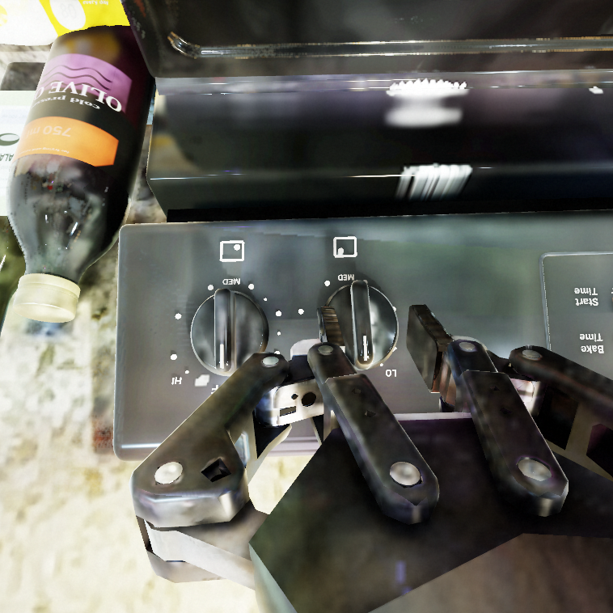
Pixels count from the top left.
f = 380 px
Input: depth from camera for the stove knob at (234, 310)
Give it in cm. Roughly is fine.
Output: 21 centimetres
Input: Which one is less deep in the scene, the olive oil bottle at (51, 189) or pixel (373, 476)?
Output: Pixel (373, 476)
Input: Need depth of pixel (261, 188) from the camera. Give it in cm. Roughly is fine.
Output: 30 centimetres
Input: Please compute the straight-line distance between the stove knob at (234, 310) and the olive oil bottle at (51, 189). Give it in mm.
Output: 142 millimetres
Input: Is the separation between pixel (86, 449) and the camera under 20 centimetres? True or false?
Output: False
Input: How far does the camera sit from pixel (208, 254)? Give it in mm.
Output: 234 millimetres
